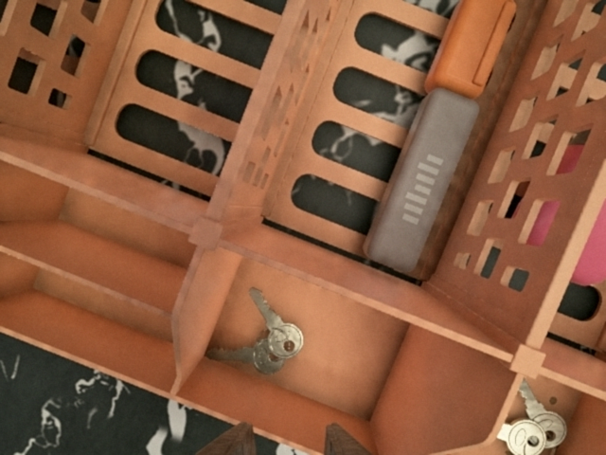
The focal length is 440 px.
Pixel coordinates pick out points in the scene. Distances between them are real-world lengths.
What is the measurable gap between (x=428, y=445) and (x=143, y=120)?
0.547ft

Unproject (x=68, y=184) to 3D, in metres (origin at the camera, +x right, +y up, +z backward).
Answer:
(-0.055, 0.010, -0.102)

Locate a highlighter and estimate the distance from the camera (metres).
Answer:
[391,233], 0.166 metres

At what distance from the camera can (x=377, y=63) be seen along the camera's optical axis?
7.21 inches

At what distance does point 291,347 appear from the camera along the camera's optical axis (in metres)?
0.192

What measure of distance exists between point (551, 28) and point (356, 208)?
3.93 inches

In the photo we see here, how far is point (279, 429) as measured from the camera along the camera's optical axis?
15.7 centimetres

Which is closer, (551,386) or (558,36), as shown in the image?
(558,36)

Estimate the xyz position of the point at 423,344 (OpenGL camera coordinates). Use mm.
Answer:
(46, -45, -166)

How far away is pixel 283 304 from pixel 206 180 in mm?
63

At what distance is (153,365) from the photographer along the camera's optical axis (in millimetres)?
167

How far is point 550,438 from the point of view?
19.2 cm

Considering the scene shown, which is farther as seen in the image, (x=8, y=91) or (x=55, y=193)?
(x=55, y=193)

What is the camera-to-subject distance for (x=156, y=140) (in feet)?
0.629

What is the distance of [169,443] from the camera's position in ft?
0.649

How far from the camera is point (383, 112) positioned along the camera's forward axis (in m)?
0.190

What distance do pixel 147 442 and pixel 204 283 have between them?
12.1cm

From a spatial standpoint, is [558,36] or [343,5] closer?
[558,36]
